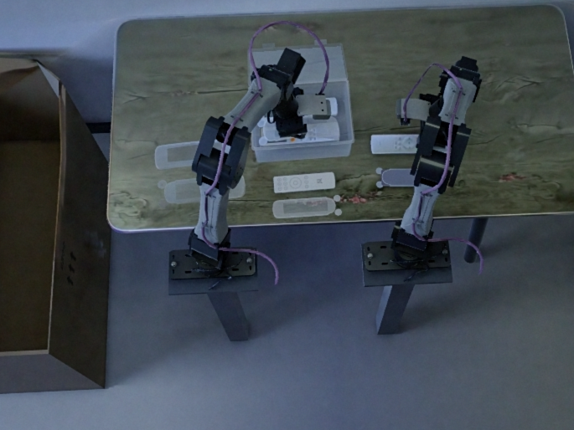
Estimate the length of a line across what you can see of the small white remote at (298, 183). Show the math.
Physical size ≈ 15.0 cm
Opposite edges: (274, 185), (335, 180)
Apparent size = √((335 − 274)² + (185 − 180)²) = 61 px
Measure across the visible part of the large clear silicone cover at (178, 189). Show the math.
Physical size ≈ 6.2 cm
Opposite edges: (178, 179), (180, 203)
Apparent size = √((180 − 178)² + (203 − 179)²) = 24 px
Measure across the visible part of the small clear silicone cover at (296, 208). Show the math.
Physical size ≈ 15.3 cm
Opposite edges: (273, 210), (335, 205)
Apparent size = √((335 − 273)² + (210 − 205)²) = 62 px
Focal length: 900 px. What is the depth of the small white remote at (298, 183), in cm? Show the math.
Depth = focal length × physical size / apparent size = 900 × 15.0 / 61 = 221.3 cm
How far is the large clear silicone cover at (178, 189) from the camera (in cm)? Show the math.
Depth = focal length × physical size / apparent size = 900 × 6.2 / 24 = 232.5 cm
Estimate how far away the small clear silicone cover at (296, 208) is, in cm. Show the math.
Depth = focal length × physical size / apparent size = 900 × 15.3 / 62 = 222.1 cm
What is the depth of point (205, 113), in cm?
229.8
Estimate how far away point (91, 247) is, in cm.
267.2
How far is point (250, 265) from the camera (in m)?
2.10
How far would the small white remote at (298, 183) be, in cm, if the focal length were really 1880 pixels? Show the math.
Depth = focal length × physical size / apparent size = 1880 × 15.0 / 61 = 462.3 cm
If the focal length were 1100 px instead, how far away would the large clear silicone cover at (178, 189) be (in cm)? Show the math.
Depth = focal length × physical size / apparent size = 1100 × 6.2 / 24 = 284.2 cm
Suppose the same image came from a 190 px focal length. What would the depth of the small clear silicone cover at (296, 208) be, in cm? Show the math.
Depth = focal length × physical size / apparent size = 190 × 15.3 / 62 = 46.9 cm
